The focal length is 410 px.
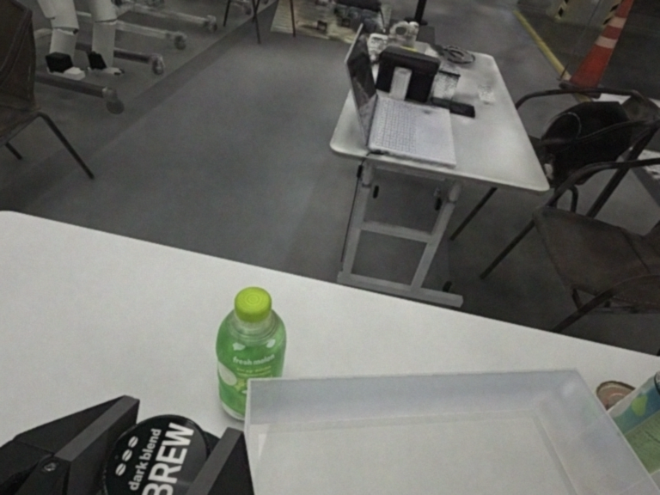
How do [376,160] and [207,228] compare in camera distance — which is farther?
[207,228]

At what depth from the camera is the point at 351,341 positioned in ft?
1.644

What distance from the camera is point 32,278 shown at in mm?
505

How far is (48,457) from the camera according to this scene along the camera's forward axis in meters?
0.126

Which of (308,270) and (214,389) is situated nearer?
(214,389)

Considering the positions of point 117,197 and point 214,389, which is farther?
point 117,197

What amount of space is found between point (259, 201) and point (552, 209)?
125.7cm

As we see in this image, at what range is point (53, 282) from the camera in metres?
0.506

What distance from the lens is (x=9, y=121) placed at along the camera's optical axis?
4.829 feet

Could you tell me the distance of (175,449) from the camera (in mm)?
150

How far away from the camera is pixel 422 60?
131.5 cm

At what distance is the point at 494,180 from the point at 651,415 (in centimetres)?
81.3

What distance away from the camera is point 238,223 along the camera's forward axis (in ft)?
6.012

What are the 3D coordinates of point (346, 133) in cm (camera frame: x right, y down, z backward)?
(4.8, -32.3, -115.0)

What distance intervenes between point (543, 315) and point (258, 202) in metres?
1.357

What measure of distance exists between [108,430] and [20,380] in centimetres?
36.2

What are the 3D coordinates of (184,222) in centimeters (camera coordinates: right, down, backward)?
(-64.3, -11.2, -179.2)
